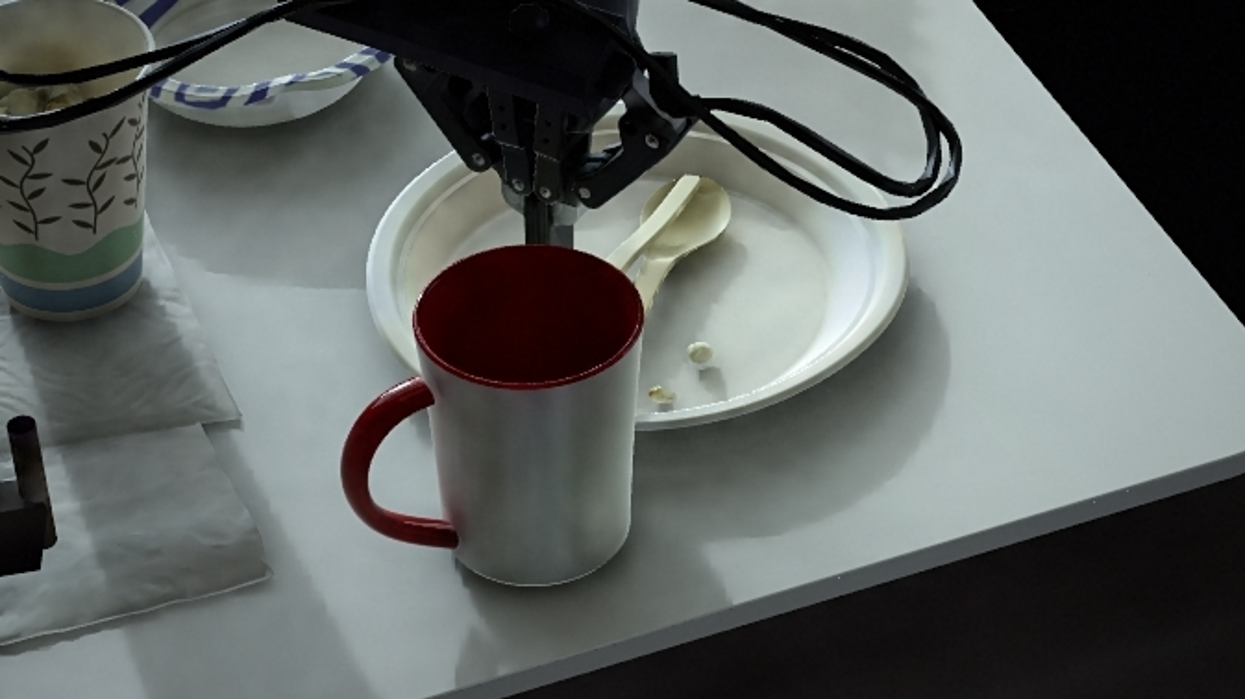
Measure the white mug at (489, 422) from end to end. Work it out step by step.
Actual span ≈ 12.9 cm
Opposite edges: (479, 574), (502, 246)
Span in the image = √((502 - 479)² + (574 - 246)²) = 329 px
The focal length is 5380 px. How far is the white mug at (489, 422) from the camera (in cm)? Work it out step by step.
Depth = focal length · actual span / span in the image = 5380 · 12.9 / 329 = 210.9 cm
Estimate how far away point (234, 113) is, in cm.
231.9
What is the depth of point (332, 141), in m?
2.33
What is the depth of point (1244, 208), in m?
3.27
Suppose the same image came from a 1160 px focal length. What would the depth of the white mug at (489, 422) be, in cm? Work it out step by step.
Depth = focal length · actual span / span in the image = 1160 · 12.9 / 329 = 45.5 cm
